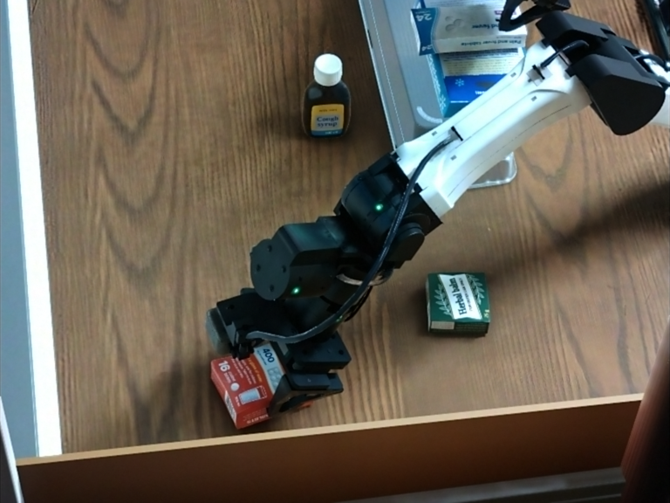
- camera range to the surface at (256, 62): 210 cm
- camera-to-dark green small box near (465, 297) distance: 188 cm
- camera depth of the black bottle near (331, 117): 201 cm
